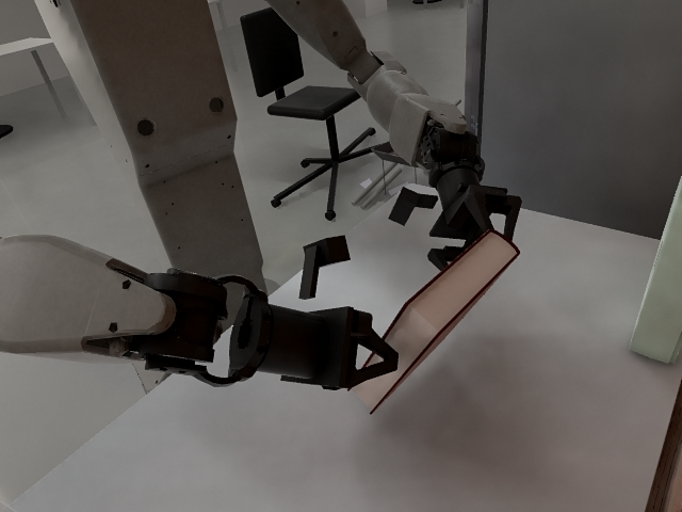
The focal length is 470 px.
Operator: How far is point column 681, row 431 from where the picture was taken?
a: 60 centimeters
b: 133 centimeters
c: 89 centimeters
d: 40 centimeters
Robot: a
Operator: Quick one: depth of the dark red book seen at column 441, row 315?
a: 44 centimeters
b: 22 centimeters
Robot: a
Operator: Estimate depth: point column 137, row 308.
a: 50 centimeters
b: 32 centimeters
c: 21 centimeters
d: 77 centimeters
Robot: b
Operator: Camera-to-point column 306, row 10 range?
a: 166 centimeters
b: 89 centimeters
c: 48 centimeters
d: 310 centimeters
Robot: b
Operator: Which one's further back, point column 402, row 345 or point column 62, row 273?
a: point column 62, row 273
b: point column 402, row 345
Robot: b
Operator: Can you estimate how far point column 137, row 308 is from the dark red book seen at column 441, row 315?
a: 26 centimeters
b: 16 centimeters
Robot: a
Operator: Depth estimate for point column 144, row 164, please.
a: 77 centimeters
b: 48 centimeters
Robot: a
